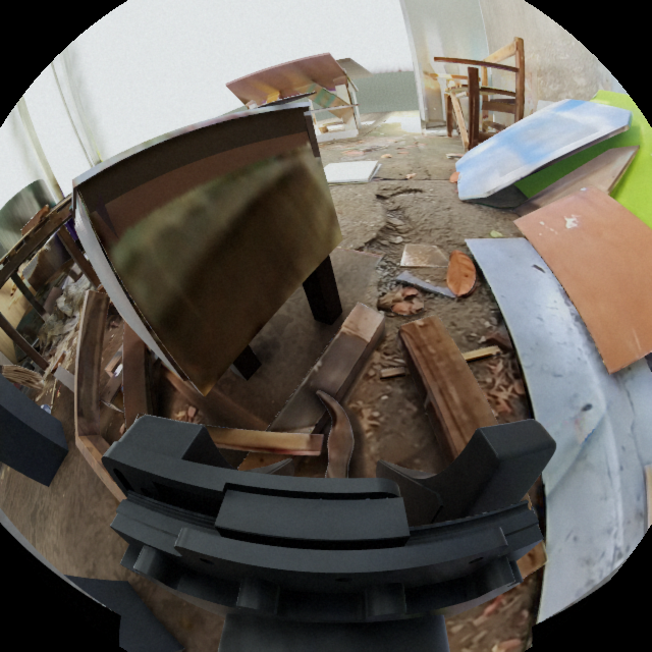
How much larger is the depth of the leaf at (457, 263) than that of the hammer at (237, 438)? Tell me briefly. Close to 22.4 cm.
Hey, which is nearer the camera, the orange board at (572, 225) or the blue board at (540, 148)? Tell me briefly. The orange board, it seems.
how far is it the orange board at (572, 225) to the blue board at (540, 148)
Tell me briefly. Roughly 35.9 cm in a straight line.
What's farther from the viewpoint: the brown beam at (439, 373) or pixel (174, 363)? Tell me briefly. I'd go with the brown beam at (439, 373).
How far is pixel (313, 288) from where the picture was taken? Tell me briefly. Somewhere near 42.1 cm.
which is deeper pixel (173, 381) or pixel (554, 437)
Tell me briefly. Pixel (173, 381) is deeper.
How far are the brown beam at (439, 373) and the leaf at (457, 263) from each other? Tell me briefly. It's about 31.8 cm.
